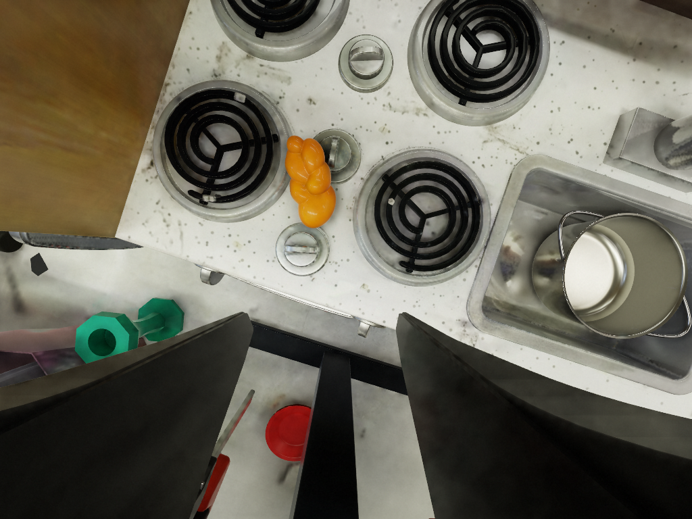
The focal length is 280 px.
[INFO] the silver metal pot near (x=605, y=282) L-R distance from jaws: 33 centimeters right
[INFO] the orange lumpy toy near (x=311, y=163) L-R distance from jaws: 2 centimeters left
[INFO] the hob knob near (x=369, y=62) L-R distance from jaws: 3 centimeters right
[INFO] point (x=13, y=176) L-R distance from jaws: 21 centimeters left
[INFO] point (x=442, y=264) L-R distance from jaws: 10 centimeters right
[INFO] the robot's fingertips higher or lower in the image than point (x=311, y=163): lower
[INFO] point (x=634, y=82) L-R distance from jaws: 29 centimeters right
